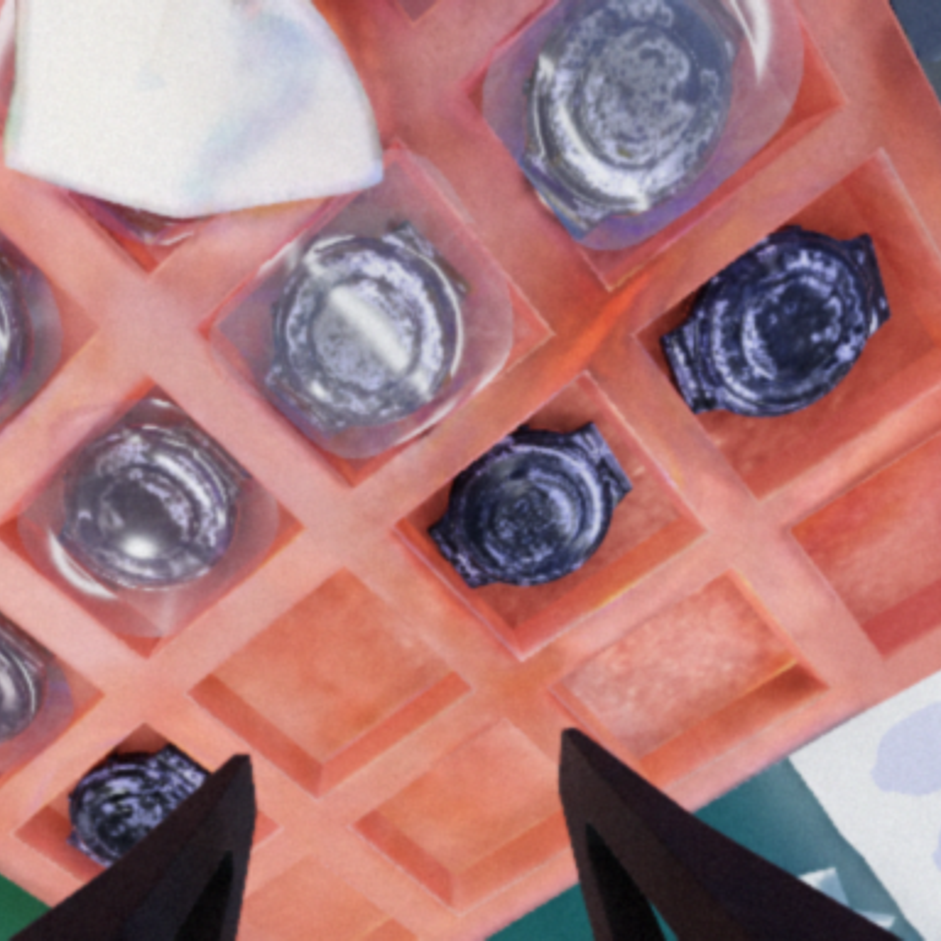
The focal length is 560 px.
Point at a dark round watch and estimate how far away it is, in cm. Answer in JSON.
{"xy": [515, 510], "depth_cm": 15.4}
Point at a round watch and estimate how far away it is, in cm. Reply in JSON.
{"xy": [692, 96], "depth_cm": 12.5}
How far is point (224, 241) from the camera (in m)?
0.13
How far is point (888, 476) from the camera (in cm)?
16.7
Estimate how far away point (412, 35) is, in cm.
12.1
